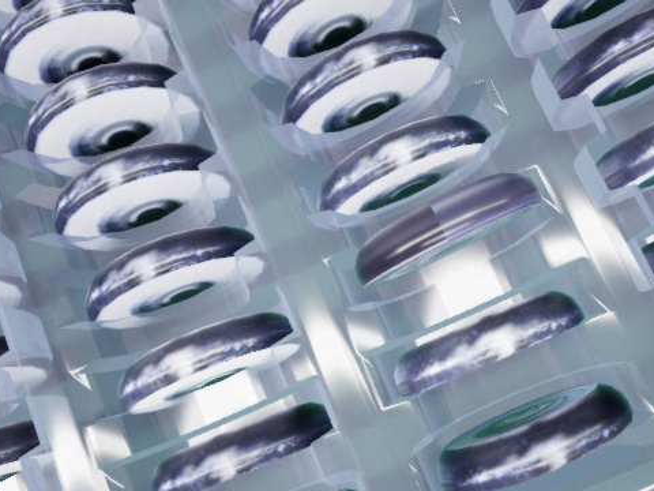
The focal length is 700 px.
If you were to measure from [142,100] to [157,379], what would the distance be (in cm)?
6.0

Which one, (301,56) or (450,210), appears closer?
(450,210)

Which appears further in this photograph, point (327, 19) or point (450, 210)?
point (327, 19)

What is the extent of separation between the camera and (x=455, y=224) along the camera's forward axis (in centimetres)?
12.3

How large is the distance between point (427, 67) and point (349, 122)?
21 mm

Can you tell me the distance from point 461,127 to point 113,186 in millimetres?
69

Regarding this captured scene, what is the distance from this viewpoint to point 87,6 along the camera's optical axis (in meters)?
0.147

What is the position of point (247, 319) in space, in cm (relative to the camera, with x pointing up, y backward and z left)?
(-1.5, -13.8, 1.6)

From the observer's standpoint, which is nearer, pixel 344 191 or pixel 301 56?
pixel 344 191

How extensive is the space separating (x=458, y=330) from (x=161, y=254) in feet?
0.190

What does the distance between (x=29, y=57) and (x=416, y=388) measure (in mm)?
109

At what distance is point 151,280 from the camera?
0.443 feet

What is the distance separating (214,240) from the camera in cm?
13.9

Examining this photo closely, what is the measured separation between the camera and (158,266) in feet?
0.440

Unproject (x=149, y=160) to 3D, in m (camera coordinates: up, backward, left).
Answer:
(0.017, -0.139, 0.035)

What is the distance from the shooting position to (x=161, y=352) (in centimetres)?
13.3

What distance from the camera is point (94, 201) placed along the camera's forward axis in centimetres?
14.0

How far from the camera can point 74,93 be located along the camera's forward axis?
14.2cm

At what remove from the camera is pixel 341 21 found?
6.03 inches

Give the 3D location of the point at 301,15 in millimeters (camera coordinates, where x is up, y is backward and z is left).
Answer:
(48, -145, 5)

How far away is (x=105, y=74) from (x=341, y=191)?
5.4 centimetres
